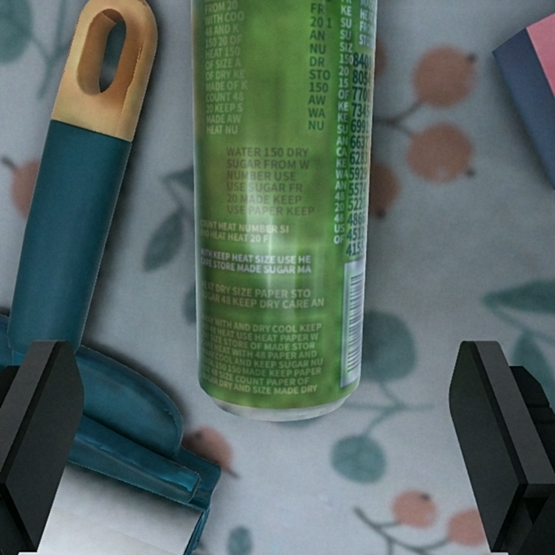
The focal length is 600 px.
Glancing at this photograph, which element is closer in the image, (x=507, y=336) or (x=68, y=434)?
(x=68, y=434)

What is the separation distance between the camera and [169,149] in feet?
0.749

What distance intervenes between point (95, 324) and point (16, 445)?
145 millimetres

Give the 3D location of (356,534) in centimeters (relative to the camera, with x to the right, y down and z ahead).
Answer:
(3.3, 10.8, 25.3)

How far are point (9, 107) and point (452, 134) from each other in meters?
0.166

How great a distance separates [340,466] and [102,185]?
0.474ft

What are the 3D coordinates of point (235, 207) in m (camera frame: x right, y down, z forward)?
(-0.012, -0.020, 0.176)

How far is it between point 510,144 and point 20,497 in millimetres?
184

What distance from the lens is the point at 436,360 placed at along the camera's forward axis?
233mm

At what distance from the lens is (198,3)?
6.88 inches

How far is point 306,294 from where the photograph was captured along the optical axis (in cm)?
17.9

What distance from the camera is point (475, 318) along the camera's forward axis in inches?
8.97

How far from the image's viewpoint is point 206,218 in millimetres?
184

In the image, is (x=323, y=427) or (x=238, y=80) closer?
(x=238, y=80)

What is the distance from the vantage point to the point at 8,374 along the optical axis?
0.411ft

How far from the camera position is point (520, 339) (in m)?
0.227
